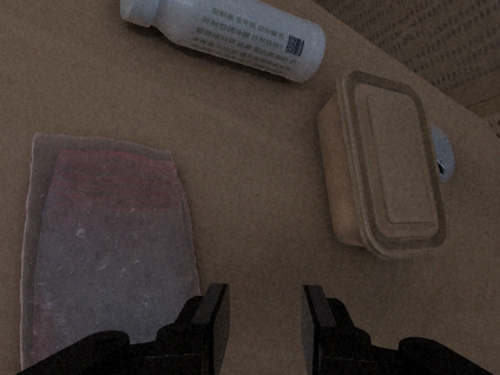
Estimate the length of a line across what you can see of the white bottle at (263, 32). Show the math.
Physical size ≈ 14.4 cm
Edges: (160, 0), (324, 52)
Apparent size = sqrt((324 - 160)^2 + (52 - 0)^2) = 172 px
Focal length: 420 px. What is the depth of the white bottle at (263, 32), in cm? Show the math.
Distance = focal length * physical size / apparent size = 420 * 14.4 / 172 = 35.2 cm
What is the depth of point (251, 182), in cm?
35.7
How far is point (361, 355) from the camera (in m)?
0.101
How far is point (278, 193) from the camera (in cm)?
37.1
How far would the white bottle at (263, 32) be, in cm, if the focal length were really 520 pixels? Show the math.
Distance = focal length * physical size / apparent size = 520 * 14.4 / 172 = 43.5 cm
